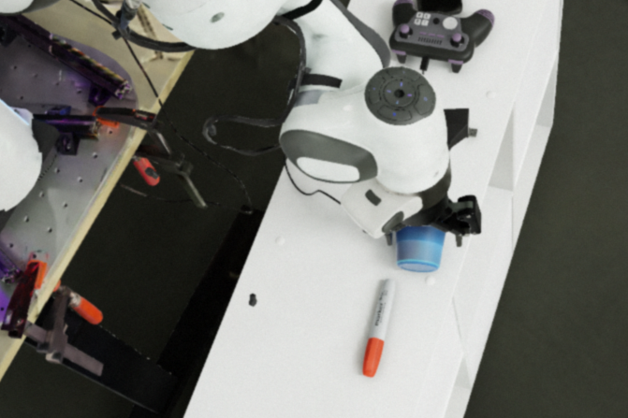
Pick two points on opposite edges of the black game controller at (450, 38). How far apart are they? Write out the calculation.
Physical size ≈ 13.0 cm
Endpoints: (394, 29), (481, 43)
Size in the image = √((481 − 394)² + (43 − 29)²) = 88 px
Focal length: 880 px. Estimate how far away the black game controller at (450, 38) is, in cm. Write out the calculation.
Distance = focal length × physical size ÷ size in the image = 880 × 13.0 ÷ 88 = 130.0 cm
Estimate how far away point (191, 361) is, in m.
1.794
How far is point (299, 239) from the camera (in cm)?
126.0
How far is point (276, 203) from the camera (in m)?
1.289
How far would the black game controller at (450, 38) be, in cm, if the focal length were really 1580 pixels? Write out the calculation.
Distance = focal length × physical size ÷ size in the image = 1580 × 13.0 ÷ 88 = 233.4 cm
